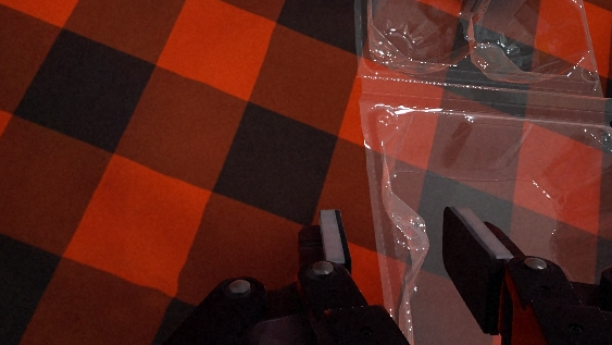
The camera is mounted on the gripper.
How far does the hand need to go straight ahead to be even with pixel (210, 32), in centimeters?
In the pointing direction, the distance still to close between the jaws and pixel (210, 32) is 6.8 cm.
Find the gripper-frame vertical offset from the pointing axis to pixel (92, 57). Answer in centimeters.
The up/down offset of pixel (92, 57) from the tool axis, in the gripper's frame, is 5.4 cm up.
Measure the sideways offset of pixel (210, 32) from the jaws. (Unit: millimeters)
The TCP must translate sideways to align with pixel (210, 32), by 67 mm left.
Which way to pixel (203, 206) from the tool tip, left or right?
Pixel (203, 206) is positioned to the gripper's left.
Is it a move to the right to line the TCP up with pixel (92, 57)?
Nope
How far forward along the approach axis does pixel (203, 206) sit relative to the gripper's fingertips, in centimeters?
Pixel (203, 206) lies ahead of the gripper tips, along the gripper axis, by 2.7 cm.
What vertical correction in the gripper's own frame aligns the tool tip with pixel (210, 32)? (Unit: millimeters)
For the arm to point straight at pixel (210, 32), its up/down shift in gripper coordinates is 63 mm up.
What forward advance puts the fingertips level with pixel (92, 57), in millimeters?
In the pointing direction, the distance still to close between the jaws and pixel (92, 57) is 51 mm.
